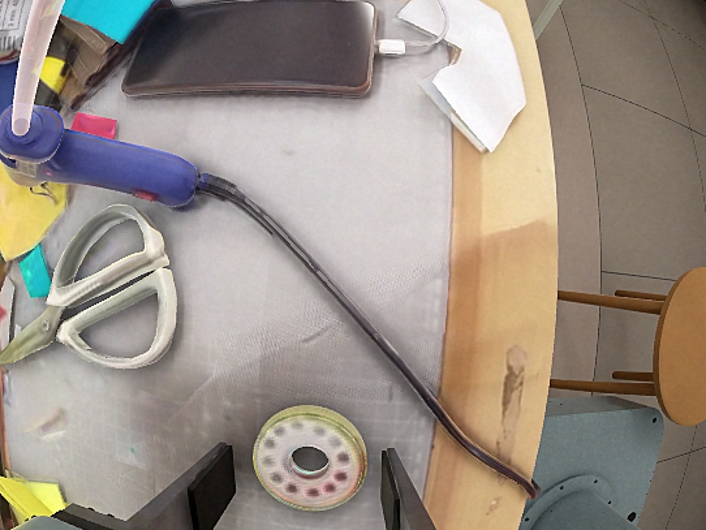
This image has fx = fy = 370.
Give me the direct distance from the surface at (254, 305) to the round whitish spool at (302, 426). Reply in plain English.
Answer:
The distance separating the surface at (254, 305) and the round whitish spool at (302, 426) is roughly 65 mm.
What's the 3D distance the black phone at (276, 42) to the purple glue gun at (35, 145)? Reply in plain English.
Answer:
The distance from the black phone at (276, 42) to the purple glue gun at (35, 145) is 145 mm.
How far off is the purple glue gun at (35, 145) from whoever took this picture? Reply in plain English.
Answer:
Relative to the camera, the purple glue gun at (35, 145) sits at a depth of 105 mm.
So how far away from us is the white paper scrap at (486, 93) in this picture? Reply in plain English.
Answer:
Measured from the camera, the white paper scrap at (486, 93) is 191 mm away.
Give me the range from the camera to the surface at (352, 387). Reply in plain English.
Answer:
In this image, the depth of the surface at (352, 387) is roughly 174 mm.
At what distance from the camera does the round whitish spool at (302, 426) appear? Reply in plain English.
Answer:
Measured from the camera, the round whitish spool at (302, 426) is 160 mm away.
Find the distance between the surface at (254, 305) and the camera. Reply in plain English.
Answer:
The camera sees the surface at (254, 305) at a depth of 179 mm.
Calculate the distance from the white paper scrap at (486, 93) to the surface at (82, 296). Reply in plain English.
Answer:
Straight-line distance, the white paper scrap at (486, 93) to the surface at (82, 296): 261 mm.
